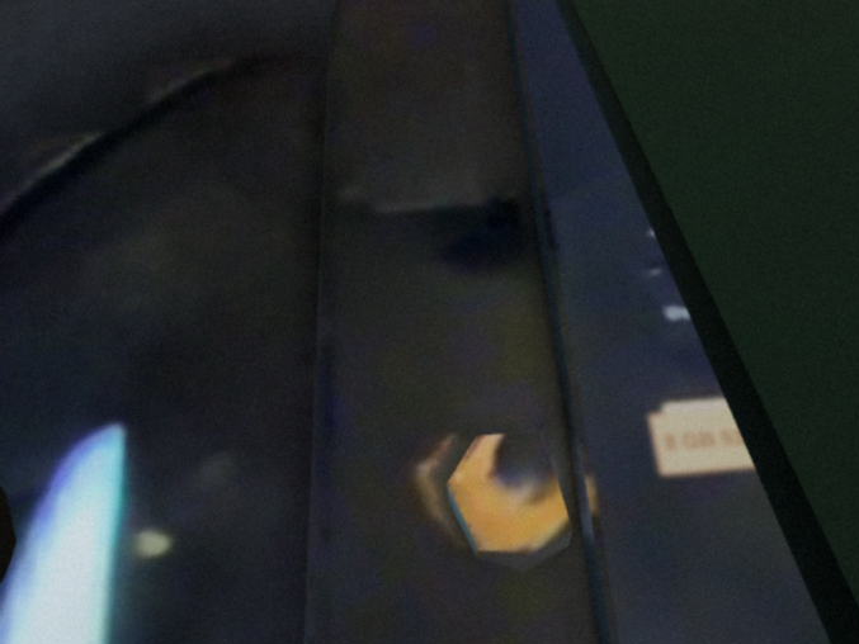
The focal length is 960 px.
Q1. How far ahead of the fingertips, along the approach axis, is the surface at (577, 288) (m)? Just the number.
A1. 0.103

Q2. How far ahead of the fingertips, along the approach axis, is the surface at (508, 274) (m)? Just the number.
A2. 0.121

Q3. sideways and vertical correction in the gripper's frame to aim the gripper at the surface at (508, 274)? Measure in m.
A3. 0.005 to the right / 0.021 down

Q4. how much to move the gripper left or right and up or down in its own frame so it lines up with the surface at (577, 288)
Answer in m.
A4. 0.018 to the right / 0.017 down

